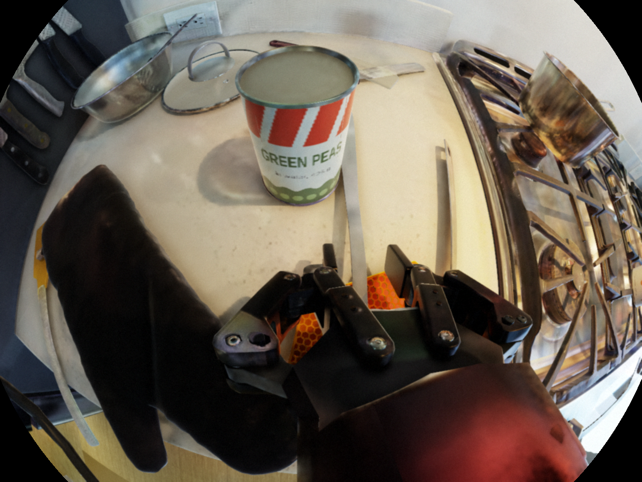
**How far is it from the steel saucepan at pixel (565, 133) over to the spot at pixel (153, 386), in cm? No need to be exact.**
I'd say 51 centimetres.

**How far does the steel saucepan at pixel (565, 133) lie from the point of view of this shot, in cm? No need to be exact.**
Maybe 17 centimetres.

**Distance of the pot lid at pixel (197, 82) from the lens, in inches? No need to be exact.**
Roughly 10 inches from the viewpoint.

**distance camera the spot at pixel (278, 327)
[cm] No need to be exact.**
10 centimetres from the camera.

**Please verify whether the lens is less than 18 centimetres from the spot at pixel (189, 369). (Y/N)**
Y.

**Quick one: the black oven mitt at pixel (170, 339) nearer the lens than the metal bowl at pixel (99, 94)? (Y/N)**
Y.

